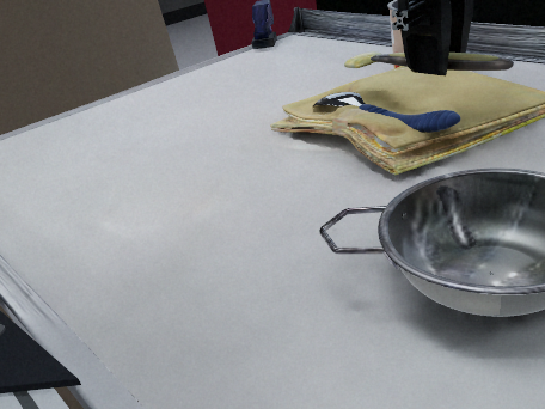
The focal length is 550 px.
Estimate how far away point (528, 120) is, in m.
0.380
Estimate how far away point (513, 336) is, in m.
0.221
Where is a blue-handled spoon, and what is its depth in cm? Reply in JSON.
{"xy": [438, 120], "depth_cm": 34.2}
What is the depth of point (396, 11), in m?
0.317
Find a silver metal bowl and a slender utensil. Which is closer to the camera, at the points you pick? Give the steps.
Silver metal bowl: pixel (493, 250), depth ≈ 26.7 cm
Slender utensil: pixel (466, 62), depth ≈ 35.4 cm
Comparison: 26.7 < 35.4
Closer: silver metal bowl
